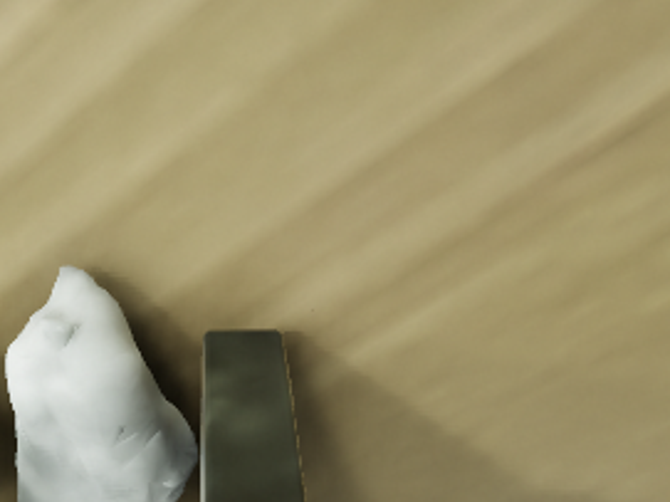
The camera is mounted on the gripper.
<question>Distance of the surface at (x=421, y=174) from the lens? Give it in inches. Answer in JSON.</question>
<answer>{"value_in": 2.9}</answer>
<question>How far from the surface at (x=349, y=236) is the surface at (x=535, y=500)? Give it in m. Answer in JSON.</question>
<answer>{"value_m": 0.040}</answer>
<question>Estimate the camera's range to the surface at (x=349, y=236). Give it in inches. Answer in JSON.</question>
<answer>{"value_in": 3.0}</answer>
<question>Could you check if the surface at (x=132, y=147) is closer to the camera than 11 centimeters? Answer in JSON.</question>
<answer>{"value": true}</answer>
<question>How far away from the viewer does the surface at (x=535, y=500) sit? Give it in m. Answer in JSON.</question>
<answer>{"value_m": 0.096}</answer>
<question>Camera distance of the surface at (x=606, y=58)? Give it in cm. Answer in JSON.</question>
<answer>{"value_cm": 7.2}</answer>
